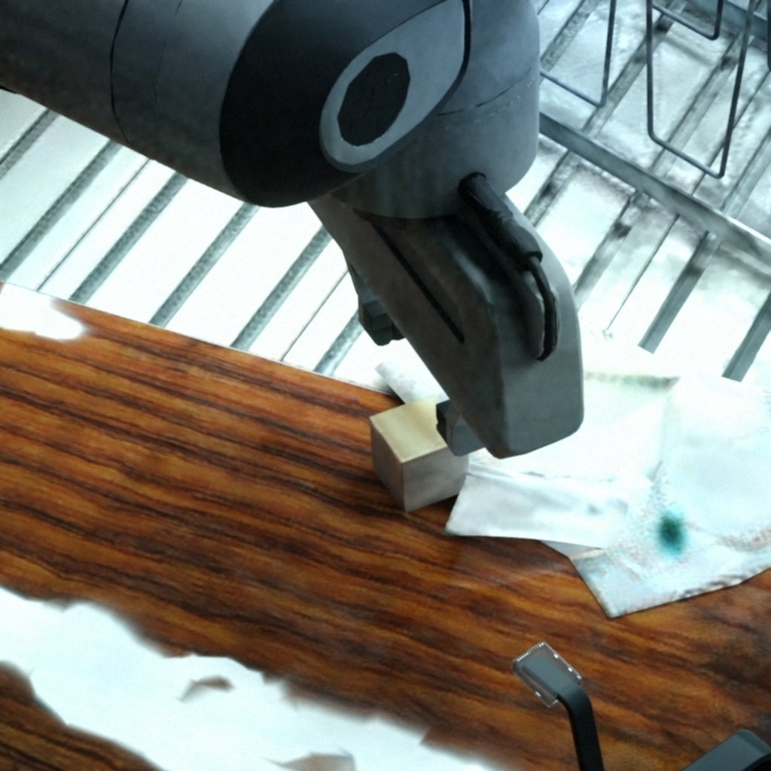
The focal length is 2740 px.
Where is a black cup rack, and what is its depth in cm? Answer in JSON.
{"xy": [563, 686], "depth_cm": 84.5}
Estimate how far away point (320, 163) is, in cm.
85.7
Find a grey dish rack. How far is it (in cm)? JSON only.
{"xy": [586, 151], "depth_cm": 125.3}
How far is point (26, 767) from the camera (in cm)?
101.5
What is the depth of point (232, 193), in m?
0.87
